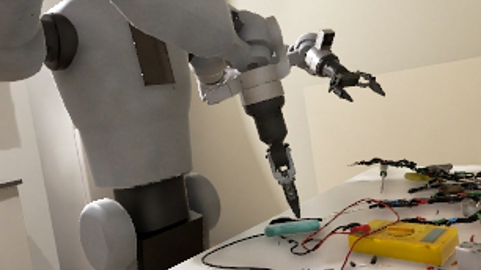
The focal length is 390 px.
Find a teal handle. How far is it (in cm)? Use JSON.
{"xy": [285, 228], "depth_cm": 65.5}
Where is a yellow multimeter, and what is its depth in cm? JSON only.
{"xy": [417, 239], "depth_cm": 50.8}
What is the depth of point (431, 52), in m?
2.004
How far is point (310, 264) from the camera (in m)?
0.542
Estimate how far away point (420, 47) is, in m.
2.035
